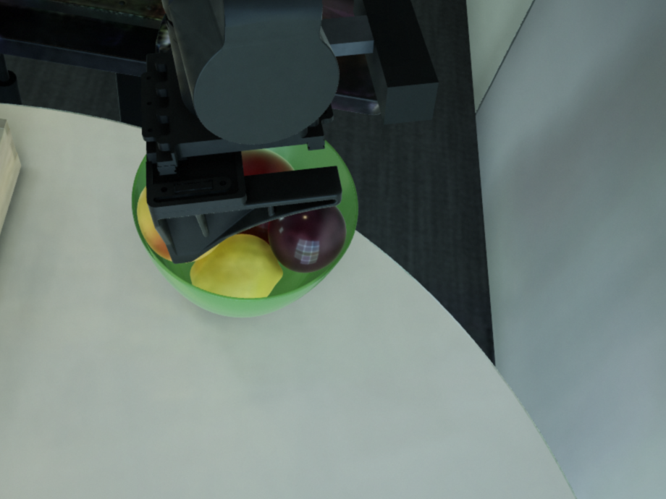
- Judging from the image, how far is the spot at (301, 43) from the spot at (448, 380)? In cm, please. Return JSON.
- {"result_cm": 34.2}
- Judging from the image, how far is the spot at (78, 468) from the spot at (368, 256)? In cm, please. Return JSON.
- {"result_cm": 26.2}
- Judging from the image, how far is the spot at (218, 84) from the spot at (266, 144)? In cm, please. Return JSON.
- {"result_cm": 11.3}
- closest to cam between the spot at (196, 255) and the spot at (218, 84)? Return JSON.
- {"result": "spot at (218, 84)"}
- Which has the larger distance to the camera, the spot at (266, 144) or the spot at (448, 380)? Return JSON.
- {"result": "spot at (448, 380)"}
- depth of the spot at (78, 468)
In cm, please. Return JSON.
- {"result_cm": 46.9}
